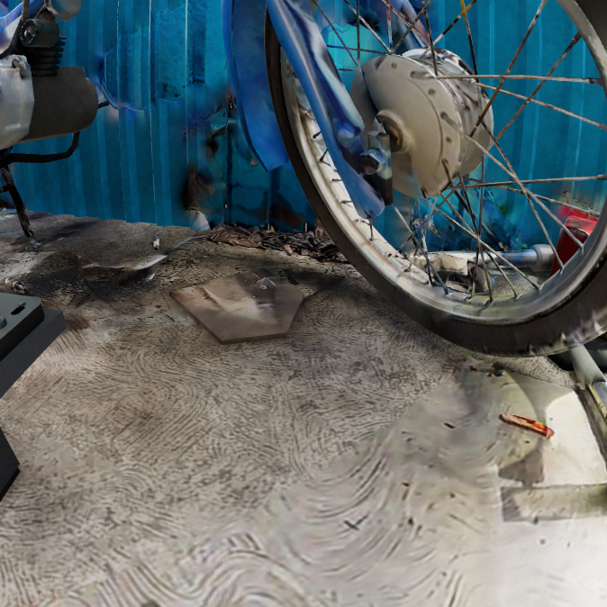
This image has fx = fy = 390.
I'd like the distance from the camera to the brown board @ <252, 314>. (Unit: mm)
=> 510 mm
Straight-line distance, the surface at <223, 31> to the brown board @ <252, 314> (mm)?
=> 400 mm
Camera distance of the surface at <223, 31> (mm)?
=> 451 mm
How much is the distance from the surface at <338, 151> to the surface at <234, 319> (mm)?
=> 253 mm
